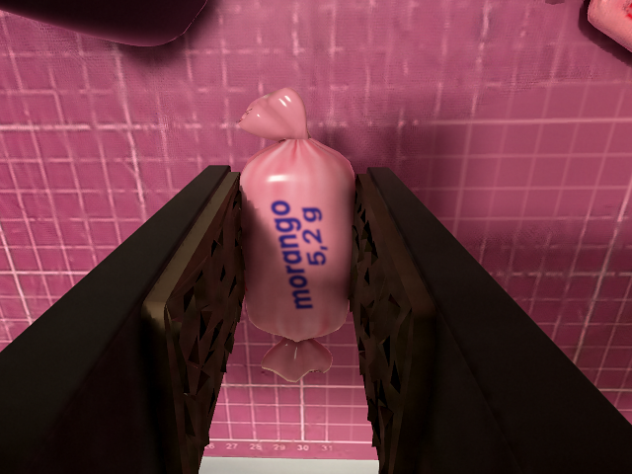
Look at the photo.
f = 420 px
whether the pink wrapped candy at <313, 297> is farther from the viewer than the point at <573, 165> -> No.
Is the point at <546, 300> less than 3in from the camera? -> No.
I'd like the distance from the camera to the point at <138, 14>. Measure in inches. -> 3.6in.
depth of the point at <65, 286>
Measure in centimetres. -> 14.5cm.
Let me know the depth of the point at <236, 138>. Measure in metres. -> 0.125m.
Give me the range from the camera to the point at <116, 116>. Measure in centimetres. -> 12.2cm.
